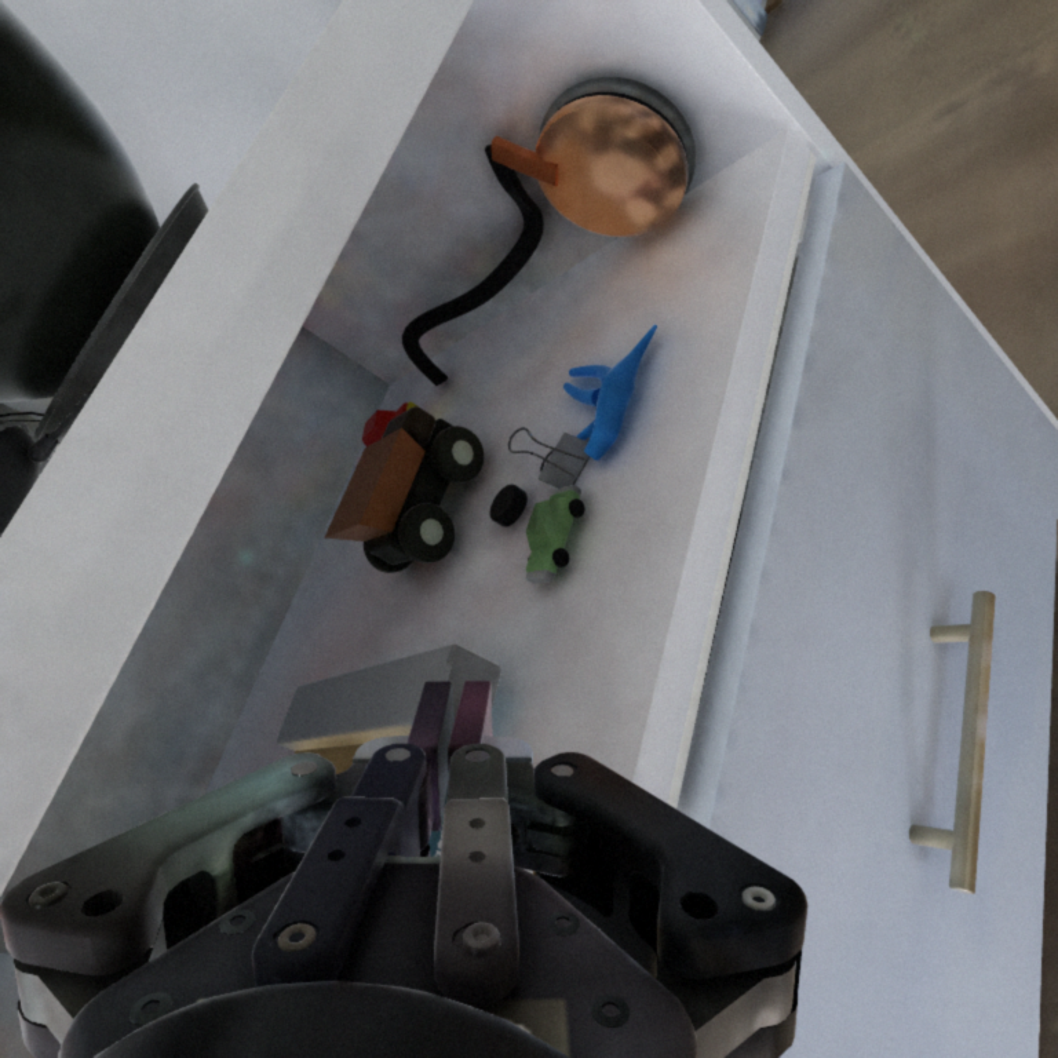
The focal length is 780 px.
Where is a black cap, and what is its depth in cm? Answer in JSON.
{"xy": [504, 510], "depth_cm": 41.6}
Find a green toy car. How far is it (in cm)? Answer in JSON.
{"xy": [551, 528], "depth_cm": 36.1}
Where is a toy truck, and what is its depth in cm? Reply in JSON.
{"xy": [379, 491], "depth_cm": 44.4}
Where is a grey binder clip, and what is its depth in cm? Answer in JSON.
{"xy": [573, 455], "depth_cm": 39.4}
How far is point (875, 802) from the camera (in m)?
0.332
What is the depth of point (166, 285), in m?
0.195
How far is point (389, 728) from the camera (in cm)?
33.4
